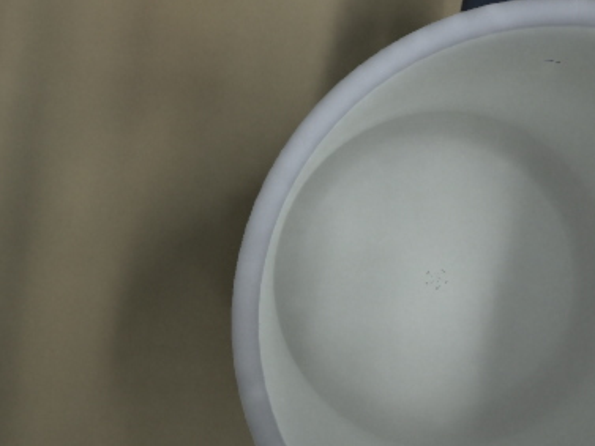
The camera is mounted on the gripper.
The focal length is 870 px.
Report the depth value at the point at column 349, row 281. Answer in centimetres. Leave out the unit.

18.5

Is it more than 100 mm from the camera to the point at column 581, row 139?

Yes

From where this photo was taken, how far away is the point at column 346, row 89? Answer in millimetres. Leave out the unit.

103

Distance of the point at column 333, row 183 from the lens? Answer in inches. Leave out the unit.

7.3

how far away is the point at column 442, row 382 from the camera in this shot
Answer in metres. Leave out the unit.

0.186

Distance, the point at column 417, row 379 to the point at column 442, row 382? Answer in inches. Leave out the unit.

0.2

